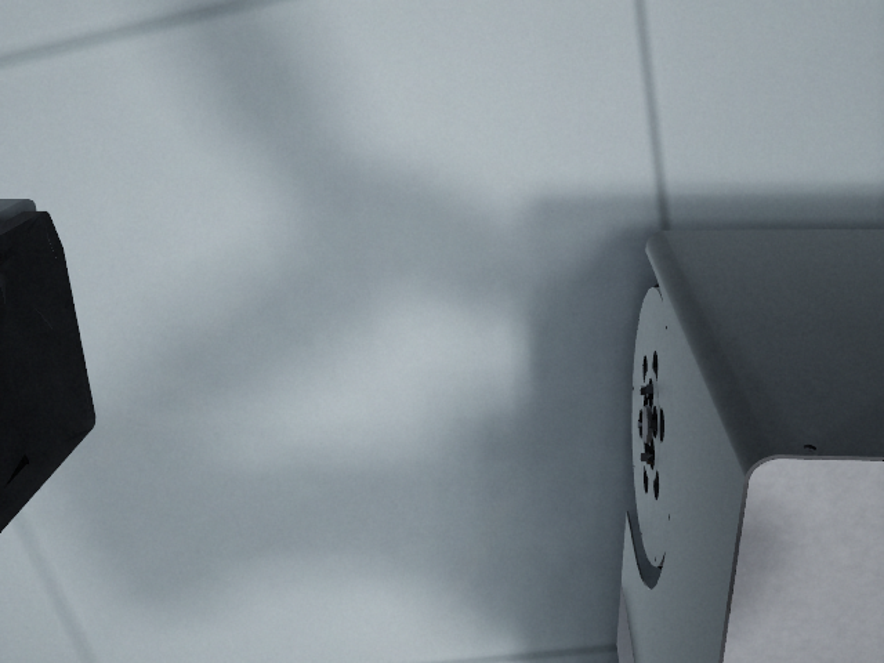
gripper to the spot at pixel column 709, row 420: go left or go right? Answer: right
How big a vertical shift, in the gripper's frame, aims the gripper at the spot at pixel column 709, row 420? Use mm. Answer: down by 153
What is the two-direction offset between the gripper axis and the spot at pixel column 772, row 515? Use mm. Answer: right by 100, down by 159
I'm teleoperating. How do I nudge the gripper in its own frame to get to the spot at pixel column 698, row 601? Use mm. Answer: right by 90, down by 237, forward by 229
What's the forward offset of the spot at pixel column 709, row 420 from the fingertips along the tool axis? Use mm. Leave out the unit. Answer: 247
